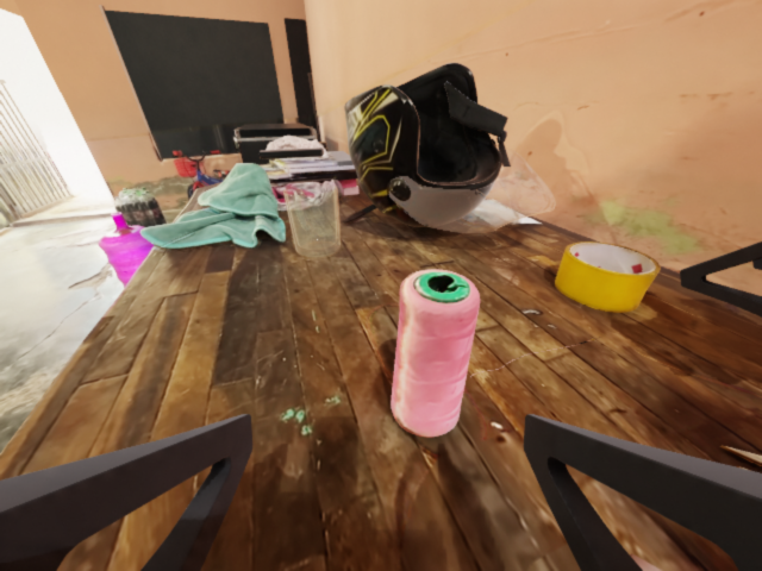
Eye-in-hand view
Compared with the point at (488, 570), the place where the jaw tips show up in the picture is higher.
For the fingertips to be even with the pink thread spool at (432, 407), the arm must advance 3 inches.
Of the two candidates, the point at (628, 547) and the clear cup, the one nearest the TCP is the point at (628, 547).
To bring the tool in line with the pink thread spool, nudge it right.
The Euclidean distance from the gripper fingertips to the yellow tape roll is 13 inches.
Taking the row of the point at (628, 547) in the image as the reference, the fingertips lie above it.
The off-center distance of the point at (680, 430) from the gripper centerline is 8 inches to the right.
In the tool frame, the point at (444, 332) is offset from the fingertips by 1 inch to the right, 1 inch up and 2 inches forward.
